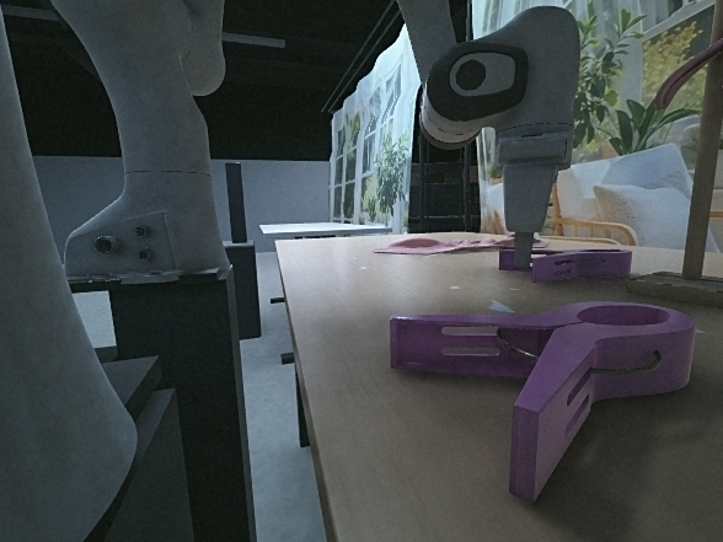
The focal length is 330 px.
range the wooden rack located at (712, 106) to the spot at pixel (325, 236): 159.6cm
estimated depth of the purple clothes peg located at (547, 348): 12.9cm
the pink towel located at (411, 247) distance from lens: 72.1cm
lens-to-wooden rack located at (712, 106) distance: 27.5cm
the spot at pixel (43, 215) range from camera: 9.5cm
